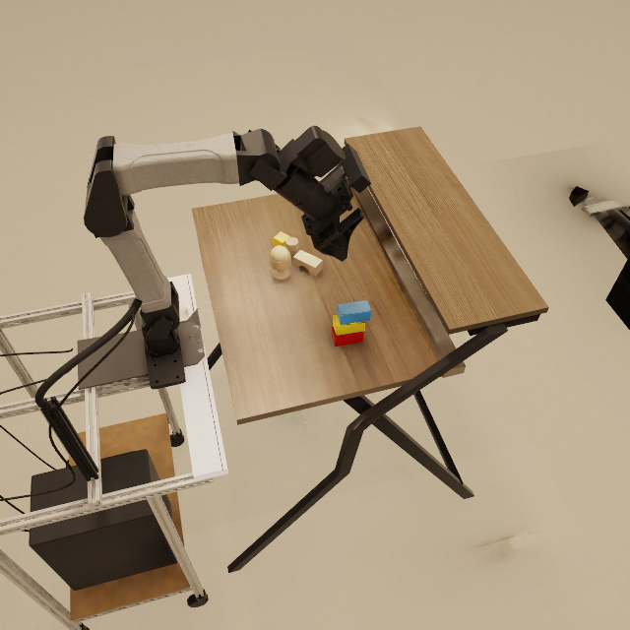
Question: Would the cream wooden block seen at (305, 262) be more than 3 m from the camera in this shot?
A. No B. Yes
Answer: A

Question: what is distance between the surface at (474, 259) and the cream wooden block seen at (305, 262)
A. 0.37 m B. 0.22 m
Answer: A

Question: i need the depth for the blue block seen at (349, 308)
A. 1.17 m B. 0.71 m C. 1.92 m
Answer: A

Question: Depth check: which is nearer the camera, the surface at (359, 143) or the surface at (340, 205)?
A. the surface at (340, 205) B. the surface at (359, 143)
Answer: A

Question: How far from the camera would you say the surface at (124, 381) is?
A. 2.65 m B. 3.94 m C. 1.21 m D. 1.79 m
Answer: C

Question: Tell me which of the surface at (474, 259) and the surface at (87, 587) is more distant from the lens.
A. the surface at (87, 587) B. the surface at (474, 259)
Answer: A

